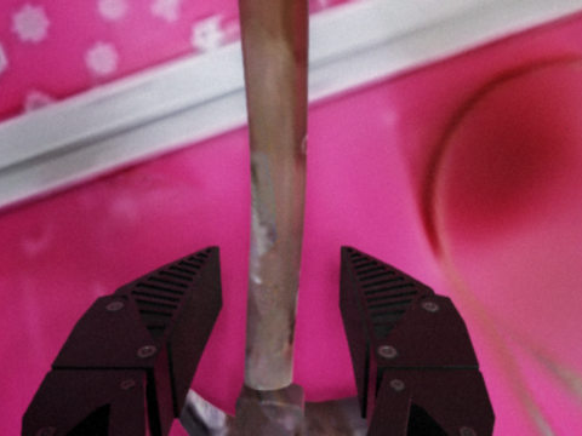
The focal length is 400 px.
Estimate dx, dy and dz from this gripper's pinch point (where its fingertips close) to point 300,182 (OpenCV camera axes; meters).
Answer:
(0.008, -0.040, 0.009)

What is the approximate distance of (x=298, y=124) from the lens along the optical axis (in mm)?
177

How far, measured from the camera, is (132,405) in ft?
0.27

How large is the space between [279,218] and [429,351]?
0.09 m

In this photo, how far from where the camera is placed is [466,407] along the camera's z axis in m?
0.08

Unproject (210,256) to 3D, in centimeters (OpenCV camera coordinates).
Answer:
(-3.1, 1.5, 15.5)

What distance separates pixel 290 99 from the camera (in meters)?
0.17

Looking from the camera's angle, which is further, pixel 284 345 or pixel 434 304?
pixel 284 345

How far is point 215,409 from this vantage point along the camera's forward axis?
7.35 inches

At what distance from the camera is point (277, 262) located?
176mm

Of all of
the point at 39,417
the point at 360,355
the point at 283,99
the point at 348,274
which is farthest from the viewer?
the point at 283,99

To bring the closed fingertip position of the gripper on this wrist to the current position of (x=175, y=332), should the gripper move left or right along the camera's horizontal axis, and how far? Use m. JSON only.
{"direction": "left", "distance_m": 0.026}

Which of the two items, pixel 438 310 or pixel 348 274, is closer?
pixel 438 310

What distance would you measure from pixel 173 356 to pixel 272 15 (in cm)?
14.0

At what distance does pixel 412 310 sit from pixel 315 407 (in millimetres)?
91

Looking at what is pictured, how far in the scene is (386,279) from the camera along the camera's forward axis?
0.14 m

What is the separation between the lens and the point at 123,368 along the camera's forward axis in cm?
9.4

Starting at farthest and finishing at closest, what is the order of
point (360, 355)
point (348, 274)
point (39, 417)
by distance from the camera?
point (348, 274) → point (360, 355) → point (39, 417)

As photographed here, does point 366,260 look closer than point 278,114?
Yes

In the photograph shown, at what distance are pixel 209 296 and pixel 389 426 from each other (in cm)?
8.8

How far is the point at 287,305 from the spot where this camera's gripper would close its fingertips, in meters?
0.02

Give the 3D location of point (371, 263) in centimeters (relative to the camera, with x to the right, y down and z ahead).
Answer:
(3.0, 1.7, 14.9)

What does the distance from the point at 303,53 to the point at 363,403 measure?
0.14 metres

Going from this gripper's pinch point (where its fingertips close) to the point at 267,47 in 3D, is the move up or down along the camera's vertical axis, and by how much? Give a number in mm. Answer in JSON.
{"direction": "up", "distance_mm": 96}

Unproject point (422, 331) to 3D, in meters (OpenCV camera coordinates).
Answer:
(0.035, 0.030, 0.107)

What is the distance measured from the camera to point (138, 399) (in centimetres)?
8.3
